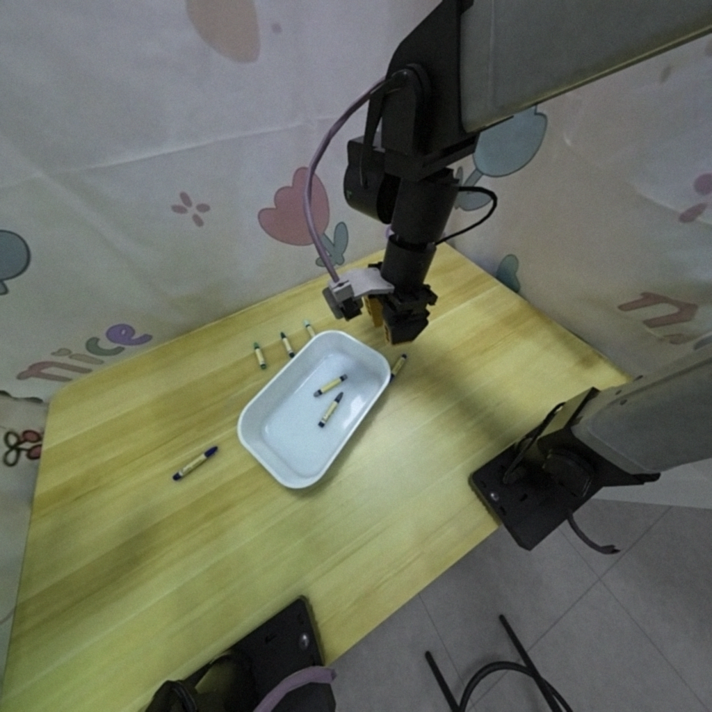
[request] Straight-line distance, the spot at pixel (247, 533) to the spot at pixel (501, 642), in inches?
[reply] 41.0 inches.
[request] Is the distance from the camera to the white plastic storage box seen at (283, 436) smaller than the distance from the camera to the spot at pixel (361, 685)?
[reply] Yes.
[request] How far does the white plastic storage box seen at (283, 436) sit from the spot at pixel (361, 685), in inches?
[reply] 38.9 inches.
